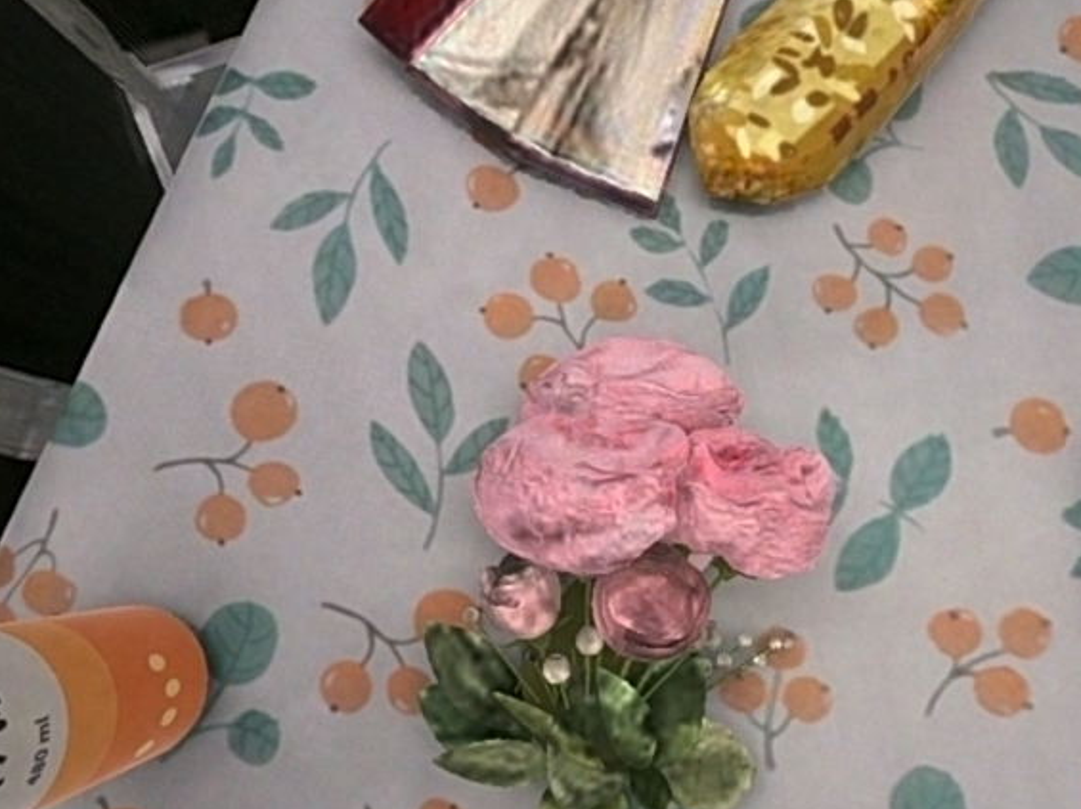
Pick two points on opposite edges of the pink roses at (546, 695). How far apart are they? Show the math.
True span ≈ 13.8 cm
Edge pixels: (428, 656), (755, 764)
Span in the image = √((755 − 428)² + (764 − 656)²) = 344 px
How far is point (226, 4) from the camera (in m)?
1.025
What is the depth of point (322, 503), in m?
0.336
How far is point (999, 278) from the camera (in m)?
0.345
